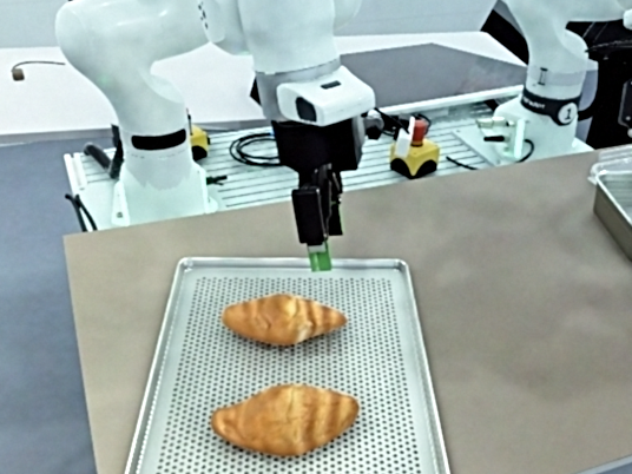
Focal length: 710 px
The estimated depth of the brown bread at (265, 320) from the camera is 81.5 centimetres.
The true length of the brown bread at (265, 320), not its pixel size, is 14.9 centimetres.
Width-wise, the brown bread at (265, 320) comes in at 6.3 centimetres.
